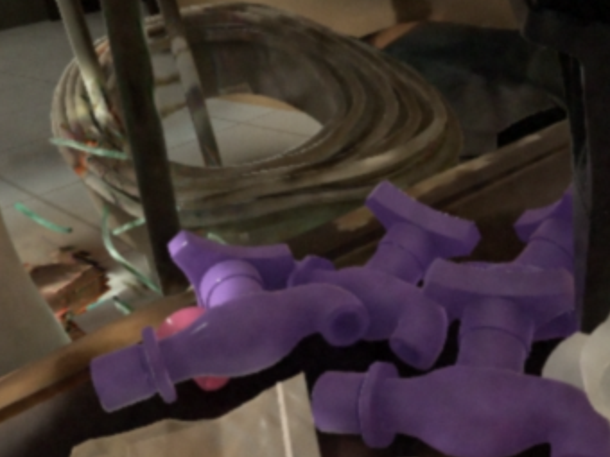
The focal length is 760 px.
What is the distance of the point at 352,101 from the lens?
0.66 m

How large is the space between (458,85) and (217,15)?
0.24m

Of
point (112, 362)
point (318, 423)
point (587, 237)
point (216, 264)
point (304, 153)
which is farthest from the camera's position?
point (304, 153)

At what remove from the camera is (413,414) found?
0.719ft

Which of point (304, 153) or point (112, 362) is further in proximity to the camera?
point (304, 153)

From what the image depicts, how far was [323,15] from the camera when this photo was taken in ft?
3.29

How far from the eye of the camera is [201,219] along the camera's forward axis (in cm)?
58.4

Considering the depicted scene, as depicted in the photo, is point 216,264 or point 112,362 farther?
point 216,264

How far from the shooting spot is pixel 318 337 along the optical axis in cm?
30.7

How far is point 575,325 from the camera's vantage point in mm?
236

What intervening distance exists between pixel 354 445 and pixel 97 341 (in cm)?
14.0

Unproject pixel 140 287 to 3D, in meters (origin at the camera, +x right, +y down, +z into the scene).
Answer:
(-0.137, 0.051, 0.690)

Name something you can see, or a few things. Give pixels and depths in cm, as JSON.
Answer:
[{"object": "purple plastic tap", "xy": [257, 330], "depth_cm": 26.4}]

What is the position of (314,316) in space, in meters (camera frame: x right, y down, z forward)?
(0.004, 0.031, 0.272)

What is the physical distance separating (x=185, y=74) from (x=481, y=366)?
1.781 ft

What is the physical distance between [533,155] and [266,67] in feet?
1.22

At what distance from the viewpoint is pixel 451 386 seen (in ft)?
0.70

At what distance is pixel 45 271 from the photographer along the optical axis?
77.2 cm
